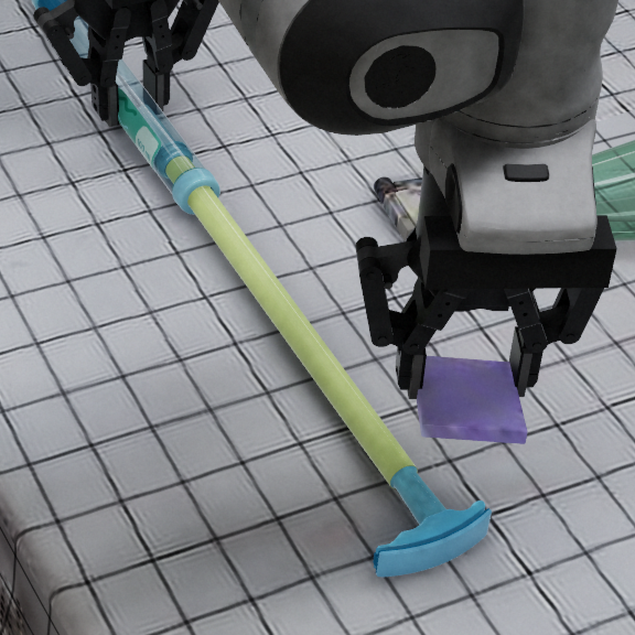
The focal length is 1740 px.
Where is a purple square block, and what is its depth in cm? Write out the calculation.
Position in the image: (450, 411)
Opposite edges: (416, 395), (520, 403)
Span in the image = √((520 − 416)² + (403 − 395)²) = 104 px
Actual span ≈ 5.8 cm
Depth = focal length × actual span / span in the image = 1740 × 5.8 / 104 = 97.0 cm
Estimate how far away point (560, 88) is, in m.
0.812
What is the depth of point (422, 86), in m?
0.757
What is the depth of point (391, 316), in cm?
95.4
